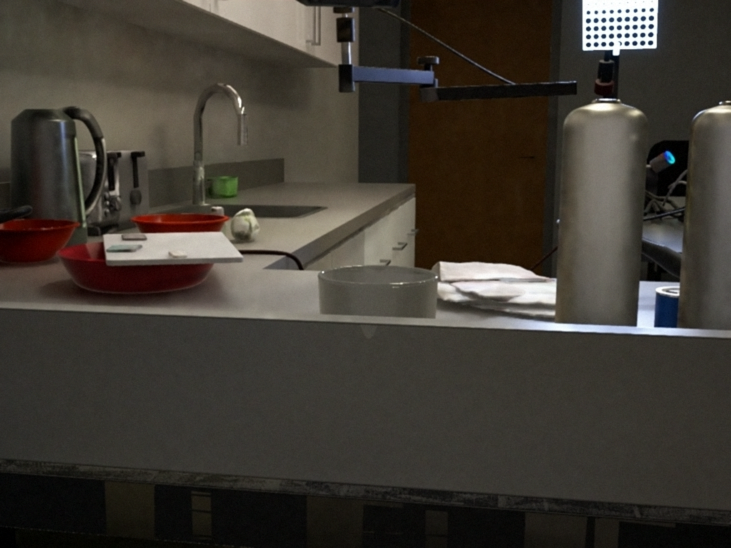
The flat white board at (144, 243) has a depth from the camera of 1167 millimeters.
Along the optical axis, the white folded towel at (459, 287) is offset behind the clear container at (413, 286) by 540 millimeters.
The distance from the camera to the spot at pixel (73, 130) comes out to 1526 millimeters.
From the lens, the spot at pixel (178, 393) is about 502 millimeters away.
In this photo, of the spot at pixel (81, 290) and the crumpled paper at (248, 222), the more distant one is the crumpled paper at (248, 222).
Between the spot at pixel (634, 41) and the spot at pixel (91, 518), the one more in the foreground is the spot at pixel (91, 518).
The distance from the camera to the spot at pixel (597, 442) is 467 millimeters.
